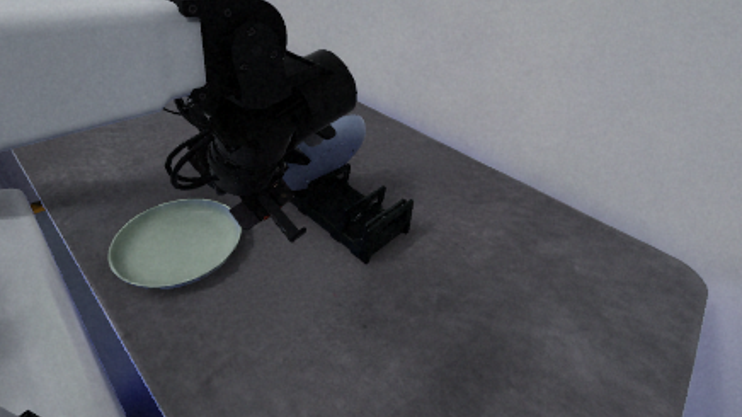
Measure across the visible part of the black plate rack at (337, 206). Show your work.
True span ≈ 18.0 cm
Edge pixels: (320, 177), (396, 238)
Span in pixels = √((396 - 320)² + (238 - 177)²) = 97 px
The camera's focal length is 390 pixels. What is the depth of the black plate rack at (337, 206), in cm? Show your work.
Depth = focal length × true span / span in pixels = 390 × 18.0 / 97 = 72.4 cm
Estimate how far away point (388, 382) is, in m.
0.496
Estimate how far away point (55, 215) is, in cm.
68.7
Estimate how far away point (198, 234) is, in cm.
67.5
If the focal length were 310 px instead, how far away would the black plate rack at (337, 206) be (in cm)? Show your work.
Depth = focal length × true span / span in pixels = 310 × 18.0 / 97 = 57.5 cm
